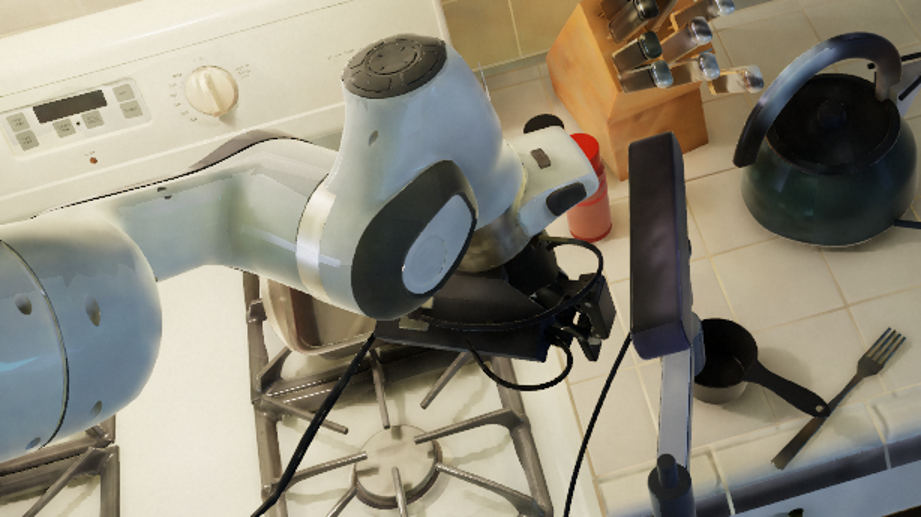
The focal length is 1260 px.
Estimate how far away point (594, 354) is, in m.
1.042
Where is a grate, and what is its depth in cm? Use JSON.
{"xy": [272, 384], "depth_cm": 128.0}
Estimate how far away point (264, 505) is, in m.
0.935
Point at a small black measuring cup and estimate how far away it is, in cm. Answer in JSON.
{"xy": [723, 367], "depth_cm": 121.0}
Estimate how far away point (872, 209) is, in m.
1.239
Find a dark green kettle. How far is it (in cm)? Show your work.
Position in the image: (822, 134)
Opposite edges: (810, 245), (852, 33)
Size in the image = √((852 - 810)² + (245 - 33)²) = 216 px
Real size ≈ 22.1 cm
Depth = focal length · real size / size in the image = 1260 · 22.1 / 216 = 128.9 cm
